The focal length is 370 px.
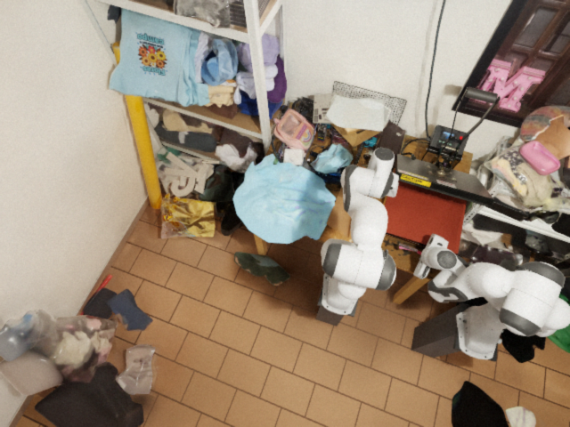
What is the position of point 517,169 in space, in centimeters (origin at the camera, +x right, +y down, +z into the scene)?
(98.9, -18.8, 159.7)

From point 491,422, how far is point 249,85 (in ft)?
7.312

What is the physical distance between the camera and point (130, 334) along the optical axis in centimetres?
238.1

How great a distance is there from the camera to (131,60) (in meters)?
1.909

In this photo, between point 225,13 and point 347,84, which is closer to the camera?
point 225,13

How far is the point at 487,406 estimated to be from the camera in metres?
2.122

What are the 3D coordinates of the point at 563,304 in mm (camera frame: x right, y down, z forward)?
(794, 260, 1069)

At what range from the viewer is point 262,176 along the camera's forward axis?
6.428 ft

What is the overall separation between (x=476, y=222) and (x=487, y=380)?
3.165 feet

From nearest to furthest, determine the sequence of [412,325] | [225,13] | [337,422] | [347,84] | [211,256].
1. [225,13]
2. [347,84]
3. [337,422]
4. [412,325]
5. [211,256]

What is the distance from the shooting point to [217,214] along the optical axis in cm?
249.7

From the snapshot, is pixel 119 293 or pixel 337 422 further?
pixel 119 293

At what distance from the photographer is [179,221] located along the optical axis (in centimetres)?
253.1

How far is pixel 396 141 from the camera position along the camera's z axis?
1987 mm

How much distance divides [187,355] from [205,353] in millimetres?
110

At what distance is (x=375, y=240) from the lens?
1.076 metres

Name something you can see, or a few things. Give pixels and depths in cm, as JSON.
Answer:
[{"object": "light blue cloth", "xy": [305, 205], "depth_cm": 186.2}, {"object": "tan cutout sheet", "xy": [560, 140], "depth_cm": 159.0}, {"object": "letter lamp", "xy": [503, 69], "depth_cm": 159.8}]

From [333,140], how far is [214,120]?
0.676 metres
